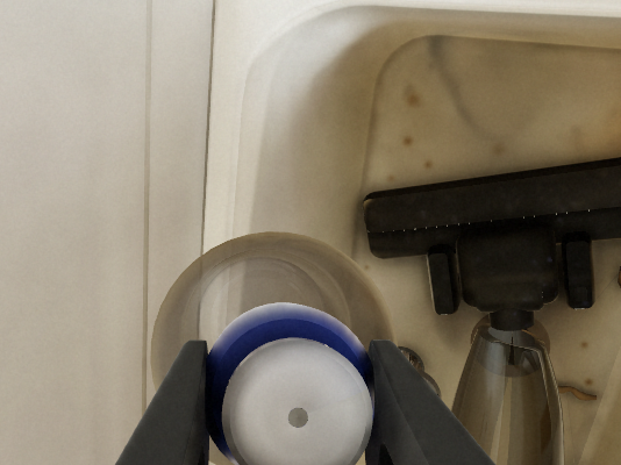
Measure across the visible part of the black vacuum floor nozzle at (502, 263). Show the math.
Physical size ≈ 13.7 cm
Edge pixels: (490, 175), (512, 331)
Size in the image = √((512 - 490)² + (331 - 175)²) = 158 px
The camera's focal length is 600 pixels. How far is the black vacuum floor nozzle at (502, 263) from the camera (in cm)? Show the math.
Depth = focal length × physical size / size in the image = 600 × 13.7 / 158 = 52.0 cm
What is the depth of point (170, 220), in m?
0.301
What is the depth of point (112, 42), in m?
0.229
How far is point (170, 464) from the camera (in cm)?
6.3
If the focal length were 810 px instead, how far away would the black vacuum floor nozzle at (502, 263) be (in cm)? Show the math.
Depth = focal length × physical size / size in the image = 810 × 13.7 / 158 = 70.2 cm
